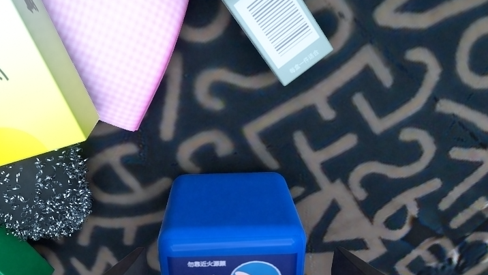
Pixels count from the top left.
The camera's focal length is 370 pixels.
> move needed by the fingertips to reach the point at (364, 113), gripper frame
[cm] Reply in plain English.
The gripper-frame move from the fingertips to the point at (364, 113) is 6 centimeters right, 5 centimeters up and 4 centimeters forward.
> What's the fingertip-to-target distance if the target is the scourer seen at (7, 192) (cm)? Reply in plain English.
The distance from the fingertips to the scourer seen at (7, 192) is 10 centimeters.
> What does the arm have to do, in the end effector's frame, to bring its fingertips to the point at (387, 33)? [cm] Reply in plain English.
In the end effector's own frame, reaching the point at (387, 33) takes a move of 6 centimeters right, 8 centimeters up and 4 centimeters forward.
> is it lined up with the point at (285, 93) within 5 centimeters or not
No.
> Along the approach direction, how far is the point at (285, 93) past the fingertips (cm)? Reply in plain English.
The along-axis distance from the fingertips to the point at (285, 93) works out to 4 centimeters.
